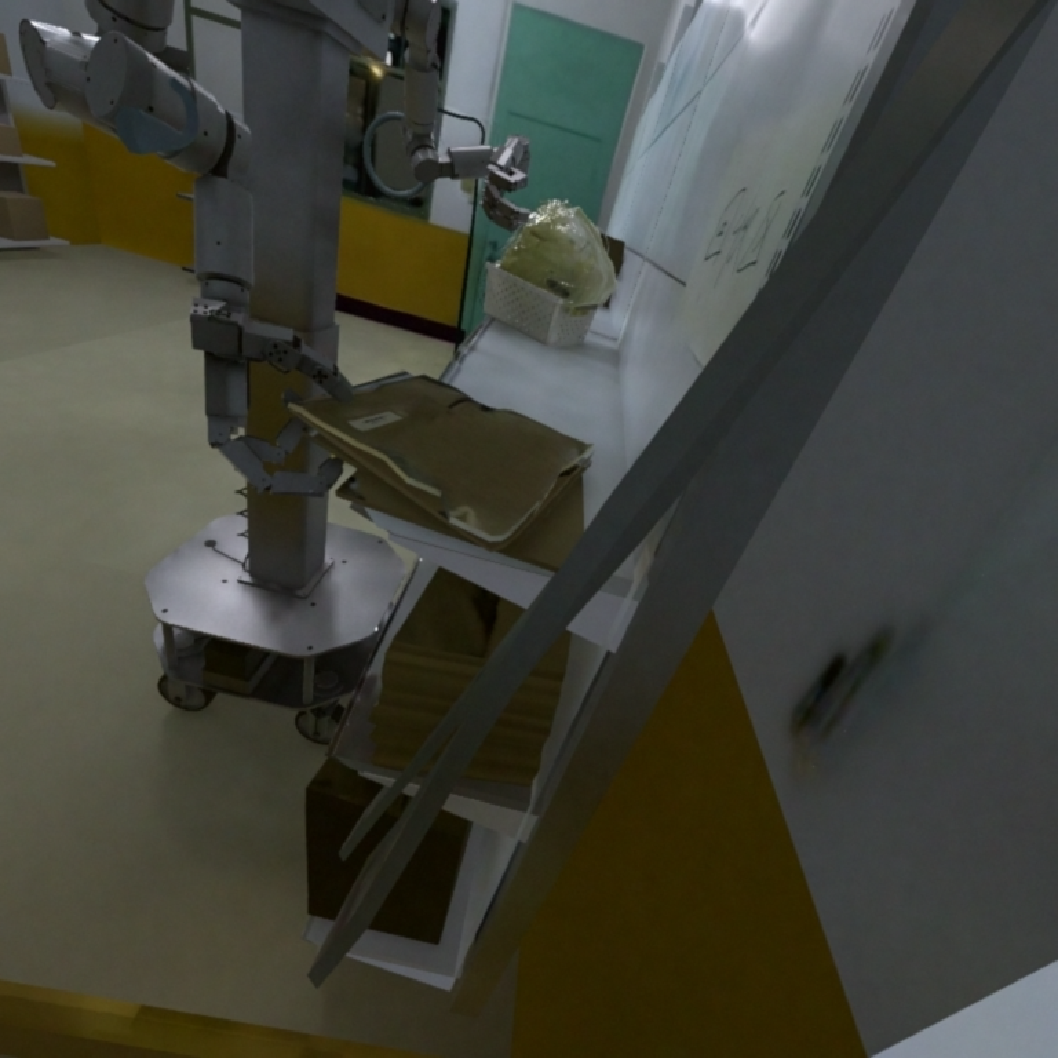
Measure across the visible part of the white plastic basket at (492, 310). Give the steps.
Actual size: about 23.4 cm
Edge pixels: (484, 291), (588, 329)
Size in the image = sqrt((588 - 484)^2 + (329 - 291)^2) = 111 px
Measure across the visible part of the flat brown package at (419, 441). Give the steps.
Actual size: about 26.1 cm
Edge pixels: (320, 399), (546, 495)
Size in the image = sqrt((546 - 320)^2 + (495 - 399)^2) = 246 px
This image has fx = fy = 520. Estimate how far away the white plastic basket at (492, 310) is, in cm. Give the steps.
Distance = focal length * actual size / size in the image = 520 * 23.4 / 111 = 109.6 cm
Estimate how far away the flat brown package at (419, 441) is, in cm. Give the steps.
Distance = focal length * actual size / size in the image = 520 * 26.1 / 246 = 55.2 cm
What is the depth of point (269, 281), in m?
0.942
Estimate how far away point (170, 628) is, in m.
1.171
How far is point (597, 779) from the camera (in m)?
0.620
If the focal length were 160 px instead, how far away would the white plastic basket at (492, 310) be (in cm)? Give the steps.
Distance = focal length * actual size / size in the image = 160 * 23.4 / 111 = 33.7 cm
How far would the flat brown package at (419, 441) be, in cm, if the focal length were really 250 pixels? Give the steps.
Distance = focal length * actual size / size in the image = 250 * 26.1 / 246 = 26.5 cm
